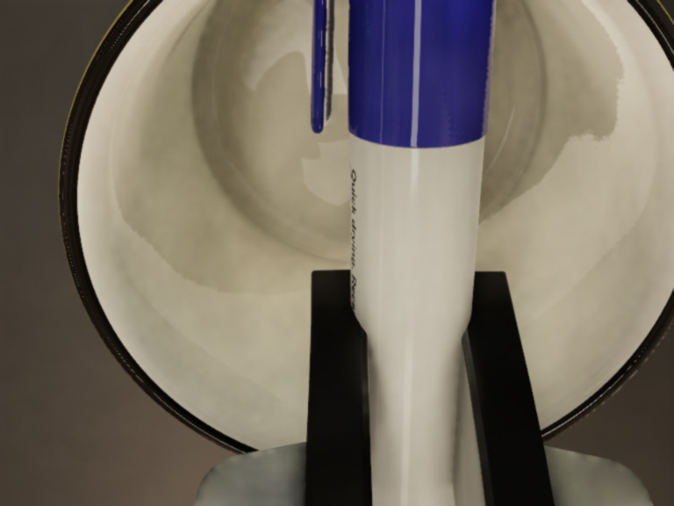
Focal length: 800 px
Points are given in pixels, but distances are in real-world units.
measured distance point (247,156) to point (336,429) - 11.8cm
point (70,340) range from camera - 23.0cm
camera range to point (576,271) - 14.8cm
